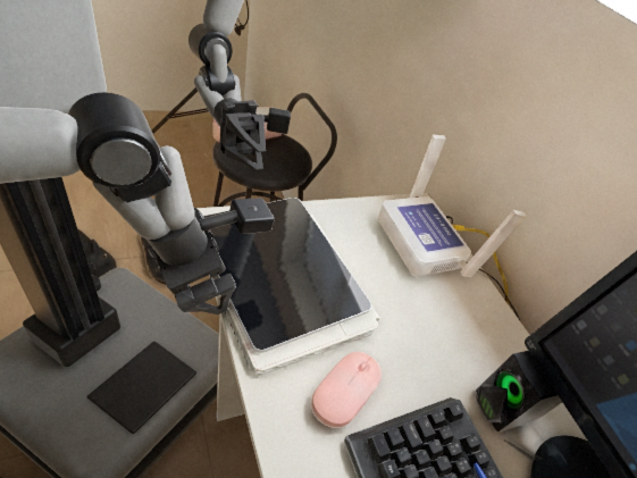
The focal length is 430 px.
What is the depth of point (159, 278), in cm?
148.4
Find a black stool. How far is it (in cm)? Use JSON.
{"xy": [290, 154], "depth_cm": 131.2}
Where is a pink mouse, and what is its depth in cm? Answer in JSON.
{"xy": [326, 401], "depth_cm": 50.6}
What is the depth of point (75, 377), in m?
1.030
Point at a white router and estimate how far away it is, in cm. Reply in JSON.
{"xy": [432, 234], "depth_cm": 72.6}
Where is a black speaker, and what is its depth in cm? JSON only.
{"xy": [512, 382], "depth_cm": 53.4}
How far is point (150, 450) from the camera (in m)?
1.018
